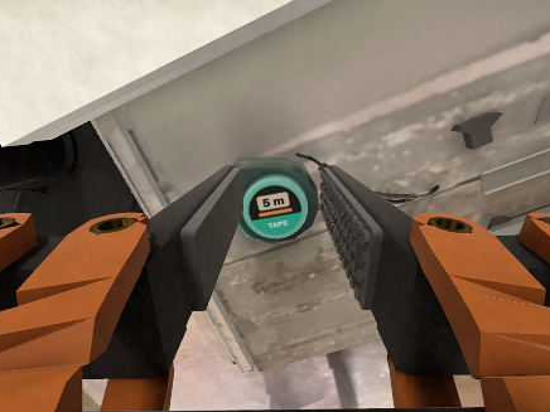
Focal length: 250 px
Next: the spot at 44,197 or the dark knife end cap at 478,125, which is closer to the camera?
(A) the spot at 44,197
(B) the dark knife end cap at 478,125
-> (B)
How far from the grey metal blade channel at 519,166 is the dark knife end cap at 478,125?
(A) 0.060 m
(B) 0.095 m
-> (A)
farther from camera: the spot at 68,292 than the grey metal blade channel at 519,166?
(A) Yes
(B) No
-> (B)
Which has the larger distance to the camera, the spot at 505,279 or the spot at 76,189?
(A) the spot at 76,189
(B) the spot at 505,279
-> (A)
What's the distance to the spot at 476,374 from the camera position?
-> 0.020 m
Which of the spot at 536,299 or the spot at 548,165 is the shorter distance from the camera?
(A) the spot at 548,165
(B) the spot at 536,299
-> (B)
